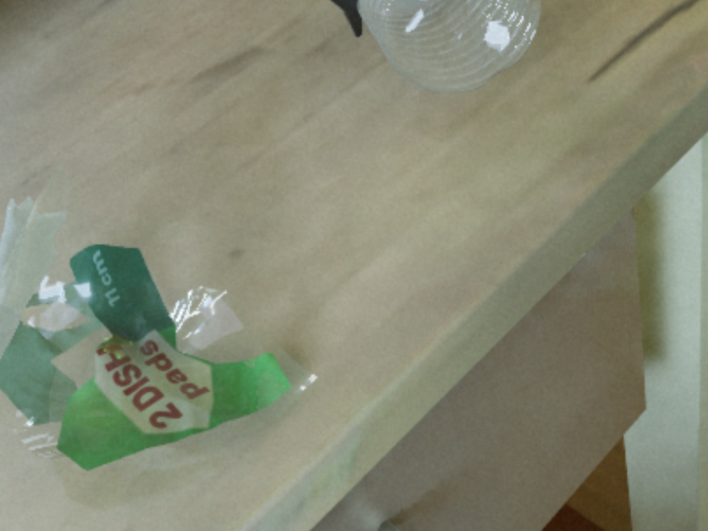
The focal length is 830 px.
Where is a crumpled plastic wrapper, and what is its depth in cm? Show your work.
Pixel: (85, 354)
Edges: (1, 241), (224, 455)
Size in pixels = √((224 - 1)² + (455 - 241)²) = 309 px
True size ≈ 9.3 cm
Depth = focal length · true size / size in pixels = 830 · 9.3 / 309 = 25.0 cm
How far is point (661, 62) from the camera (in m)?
0.335
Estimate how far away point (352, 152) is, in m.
0.348
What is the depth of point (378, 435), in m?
0.258
